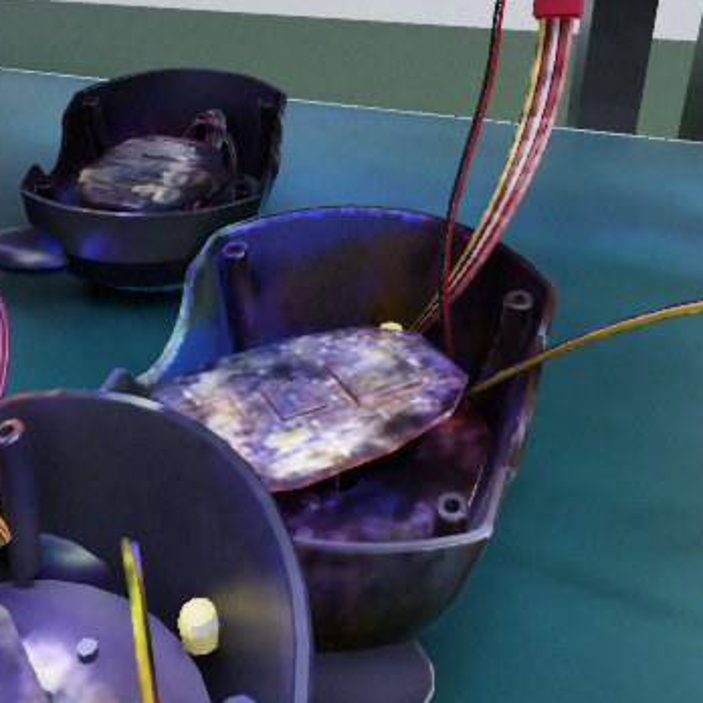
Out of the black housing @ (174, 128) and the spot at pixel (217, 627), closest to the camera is the spot at pixel (217, 627).
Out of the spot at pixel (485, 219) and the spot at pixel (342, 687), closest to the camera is the spot at pixel (342, 687).
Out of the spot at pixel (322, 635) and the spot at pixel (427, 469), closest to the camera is the spot at pixel (322, 635).
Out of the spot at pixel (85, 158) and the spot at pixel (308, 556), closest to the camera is the spot at pixel (308, 556).
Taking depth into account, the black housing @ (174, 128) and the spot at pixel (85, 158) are 4 cm apart.
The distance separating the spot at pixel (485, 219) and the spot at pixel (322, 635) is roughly 9 cm.
